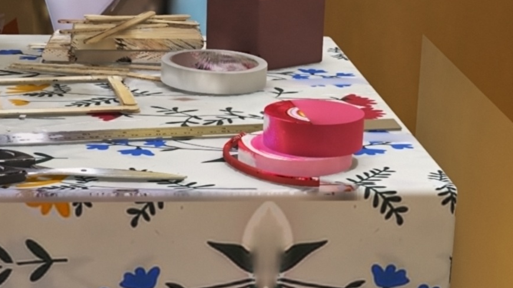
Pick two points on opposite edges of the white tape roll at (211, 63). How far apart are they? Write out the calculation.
Real size ≈ 9.2 cm
Edges: (160, 68), (266, 74)
Apparent size = √((266 − 160)² + (74 − 68)²) = 106 px
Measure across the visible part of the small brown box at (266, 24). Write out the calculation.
Real size ≈ 11.1 cm
Edges: (206, 23), (323, 26)
Apparent size = √((323 − 206)² + (26 − 23)²) = 117 px
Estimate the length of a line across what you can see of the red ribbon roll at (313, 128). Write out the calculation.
Real size ≈ 7.1 cm
Edges: (263, 126), (363, 130)
Apparent size = √((363 − 263)² + (130 − 126)²) = 100 px
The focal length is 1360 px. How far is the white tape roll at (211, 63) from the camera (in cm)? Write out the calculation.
Distance from the camera = focal length × real size / apparent size = 1360 × 9.2 / 106 = 118.0 cm
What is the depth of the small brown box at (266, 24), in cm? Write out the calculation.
Distance from the camera = focal length × real size / apparent size = 1360 × 11.1 / 117 = 129.0 cm
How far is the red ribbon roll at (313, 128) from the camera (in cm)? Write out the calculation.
Distance from the camera = focal length × real size / apparent size = 1360 × 7.1 / 100 = 96.6 cm
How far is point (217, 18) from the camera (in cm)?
127.1
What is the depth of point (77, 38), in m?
1.238
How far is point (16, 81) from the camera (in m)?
1.173
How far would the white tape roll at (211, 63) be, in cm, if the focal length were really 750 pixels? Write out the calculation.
Distance from the camera = focal length × real size / apparent size = 750 × 9.2 / 106 = 65.1 cm
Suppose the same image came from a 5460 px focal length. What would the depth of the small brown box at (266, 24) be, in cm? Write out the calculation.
Distance from the camera = focal length × real size / apparent size = 5460 × 11.1 / 117 = 518.0 cm
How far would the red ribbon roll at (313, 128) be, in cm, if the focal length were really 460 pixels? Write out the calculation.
Distance from the camera = focal length × real size / apparent size = 460 × 7.1 / 100 = 32.7 cm
